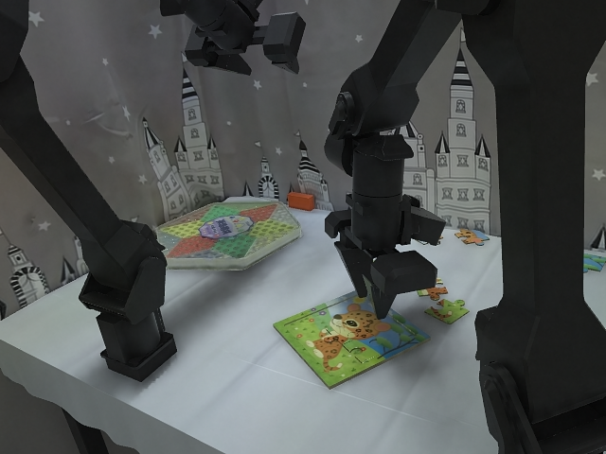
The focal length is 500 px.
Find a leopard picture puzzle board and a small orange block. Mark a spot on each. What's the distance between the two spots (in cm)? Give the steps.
Leopard picture puzzle board: pixel (326, 362), depth: about 58.1 cm
Small orange block: pixel (294, 201), depth: about 102.3 cm
Offset across the image: about 21.5 cm
Depth offset = 102.3 - 58.1 = 44.2 cm
Total distance = sqrt(offset across the image^2 + depth offset^2) = sqrt(21.5^2 + 44.2^2) = 49.2 cm
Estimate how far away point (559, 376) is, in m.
0.328
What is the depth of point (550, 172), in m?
0.298
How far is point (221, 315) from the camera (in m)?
0.700
